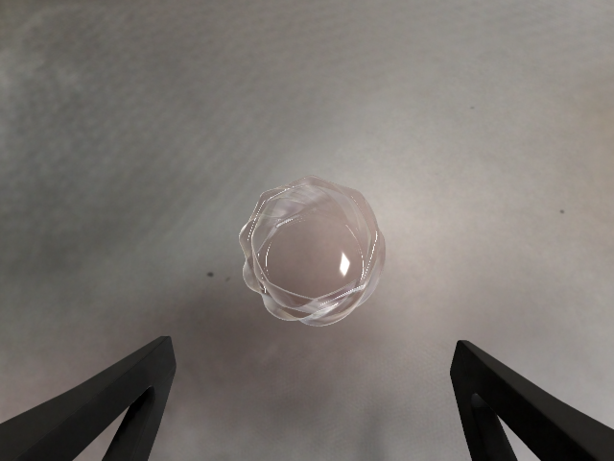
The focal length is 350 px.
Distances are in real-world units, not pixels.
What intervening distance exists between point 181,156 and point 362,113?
4.74 inches

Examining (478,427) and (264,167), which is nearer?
(478,427)

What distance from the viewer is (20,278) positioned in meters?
0.20

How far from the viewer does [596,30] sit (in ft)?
0.82

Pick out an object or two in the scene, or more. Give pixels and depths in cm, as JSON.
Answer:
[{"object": "clear pinkish faceted glass", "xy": [323, 222], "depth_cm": 20.0}]

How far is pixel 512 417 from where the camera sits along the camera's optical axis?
77 mm

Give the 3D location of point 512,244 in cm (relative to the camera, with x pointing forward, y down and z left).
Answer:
(20.0, 0.8, -11.7)

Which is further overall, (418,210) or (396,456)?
(418,210)

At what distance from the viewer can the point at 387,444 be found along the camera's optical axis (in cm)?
16.8

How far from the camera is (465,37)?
251 millimetres

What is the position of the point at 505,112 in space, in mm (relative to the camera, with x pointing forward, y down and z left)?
(230, -77, -130)

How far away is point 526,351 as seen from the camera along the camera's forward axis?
0.18 metres

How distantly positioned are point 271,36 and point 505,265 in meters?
0.22

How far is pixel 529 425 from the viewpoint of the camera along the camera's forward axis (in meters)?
0.07

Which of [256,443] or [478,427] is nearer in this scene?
[478,427]

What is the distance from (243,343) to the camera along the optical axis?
18.5 cm

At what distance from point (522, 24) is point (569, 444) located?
0.954ft

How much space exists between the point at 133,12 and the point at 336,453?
32.5 centimetres
